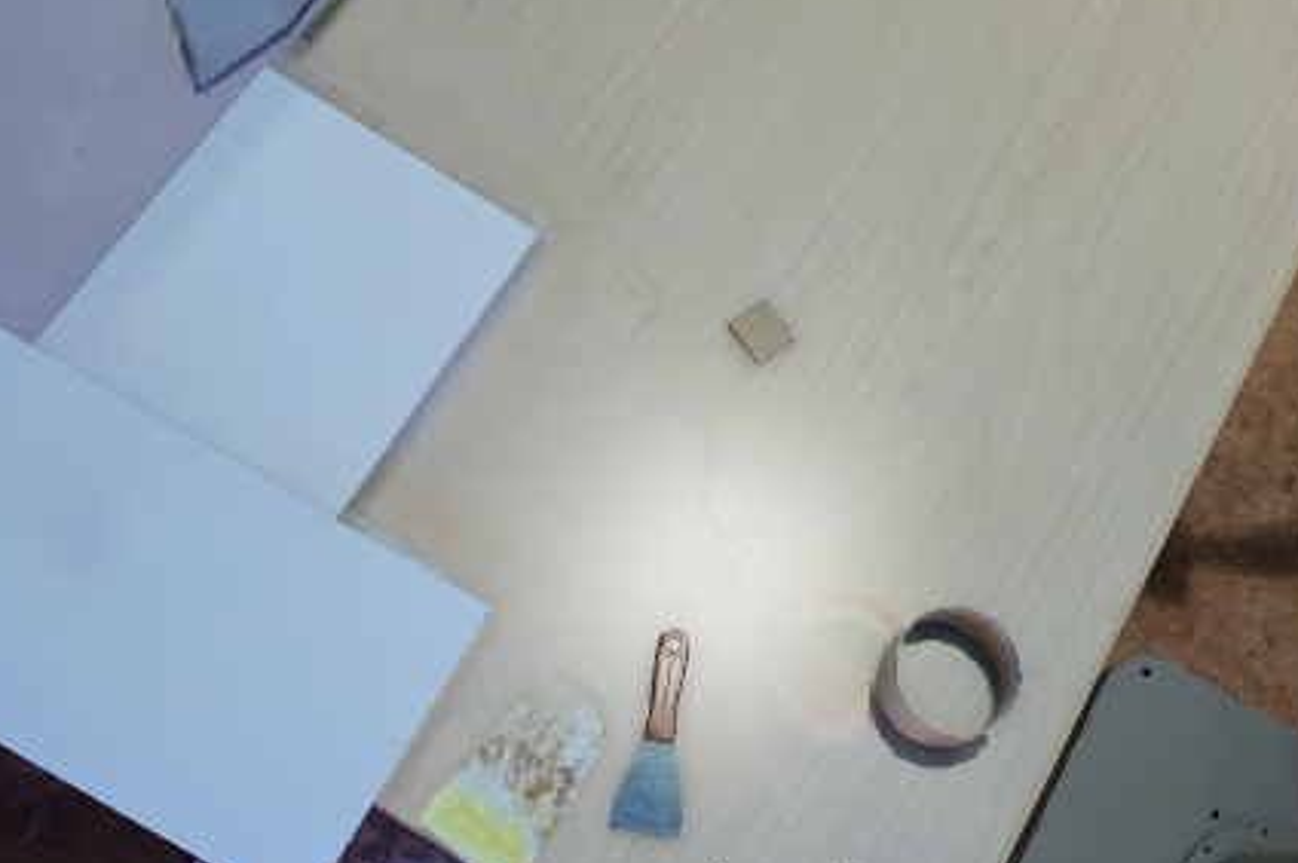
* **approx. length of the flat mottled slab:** 17 cm
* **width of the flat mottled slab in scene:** 9 cm
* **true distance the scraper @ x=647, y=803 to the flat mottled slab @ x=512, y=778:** 12 cm
